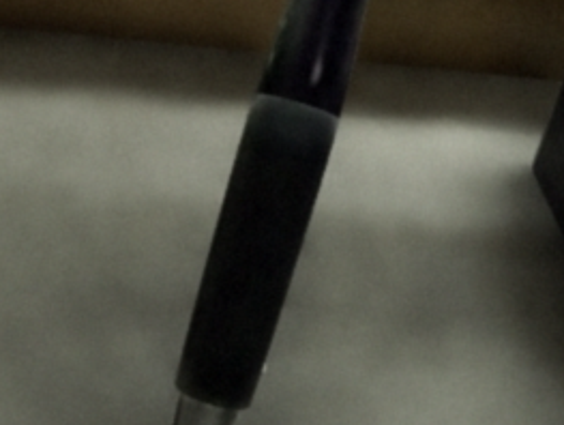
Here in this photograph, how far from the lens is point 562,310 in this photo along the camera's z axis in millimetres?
174

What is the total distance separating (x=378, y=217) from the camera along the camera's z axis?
0.186m

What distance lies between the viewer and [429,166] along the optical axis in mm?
202

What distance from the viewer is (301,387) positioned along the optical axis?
15.2 cm

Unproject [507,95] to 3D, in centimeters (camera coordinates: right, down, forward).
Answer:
(5.2, -2.7, 22.9)

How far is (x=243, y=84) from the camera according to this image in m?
0.215

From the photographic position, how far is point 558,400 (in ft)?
0.517

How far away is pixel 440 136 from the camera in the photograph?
0.211m

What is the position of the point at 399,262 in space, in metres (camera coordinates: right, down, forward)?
(0.021, 0.009, 0.177)

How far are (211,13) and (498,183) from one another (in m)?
0.074

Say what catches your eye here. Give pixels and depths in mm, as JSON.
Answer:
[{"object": "black pen", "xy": [258, 202], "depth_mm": 123}]

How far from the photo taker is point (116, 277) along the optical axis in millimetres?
163
